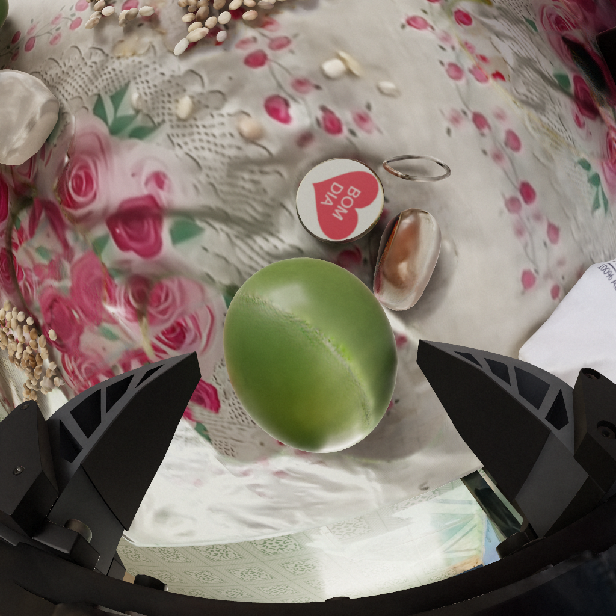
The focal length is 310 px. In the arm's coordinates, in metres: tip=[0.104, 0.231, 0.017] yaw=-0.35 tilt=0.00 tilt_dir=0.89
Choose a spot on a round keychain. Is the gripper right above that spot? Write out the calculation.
Round keychain: pixel (336, 202)
Spot straight below the gripper: (305, 333)
Gap right in the image ≈ 0.015 m
Gap up in the image ≈ 0.063 m
Image right, in the arm's axes = (cos(yaw), sin(yaw)) = (cos(-0.35), sin(-0.35)) = (0.939, -0.343)
Image up, in the arm's axes = (-sin(yaw), cos(yaw)) = (0.343, 0.939)
Move = gap right · image right + gap up · image up = 0.015 · (0.939, -0.343) + 0.063 · (0.343, 0.939) = (0.036, 0.054) m
Target = tip + move = (0.104, 0.231) + (0.036, 0.054) = (0.140, 0.285) m
Distance to move = √(0.036² + 0.054²) = 0.065 m
Lined up (within 0.02 m)? 0.065 ≥ 0.02, so no
